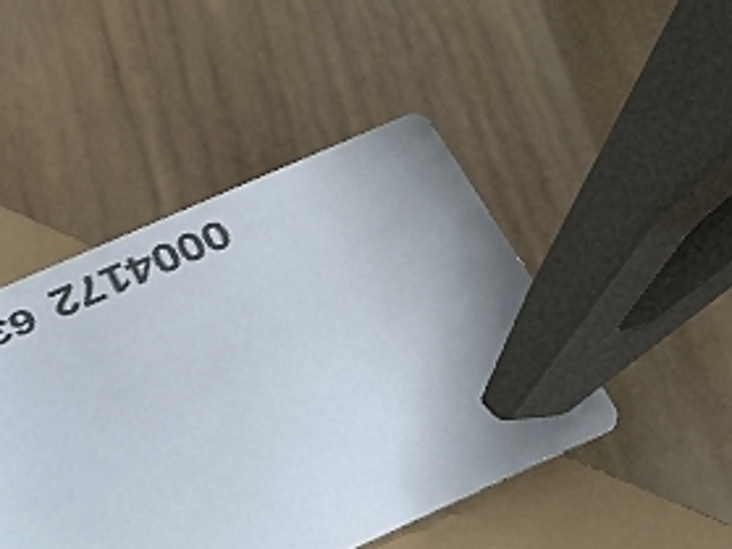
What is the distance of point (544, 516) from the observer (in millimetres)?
290

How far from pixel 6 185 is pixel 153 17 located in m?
0.04

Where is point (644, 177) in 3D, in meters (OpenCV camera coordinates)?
(0.026, -0.009, 0.219)

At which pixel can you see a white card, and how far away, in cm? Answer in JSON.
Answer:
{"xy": [237, 392], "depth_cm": 29.5}

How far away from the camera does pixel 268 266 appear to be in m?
0.30

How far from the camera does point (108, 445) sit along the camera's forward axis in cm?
29.0

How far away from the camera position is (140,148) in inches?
16.41

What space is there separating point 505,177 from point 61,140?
0.08 meters

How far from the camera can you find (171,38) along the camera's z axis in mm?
429

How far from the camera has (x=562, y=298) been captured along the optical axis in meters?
0.23

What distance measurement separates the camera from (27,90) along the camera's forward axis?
42.3 centimetres

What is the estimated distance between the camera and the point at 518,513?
11.42 inches

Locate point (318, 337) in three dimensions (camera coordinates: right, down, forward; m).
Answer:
(-0.006, 0.008, 0.299)
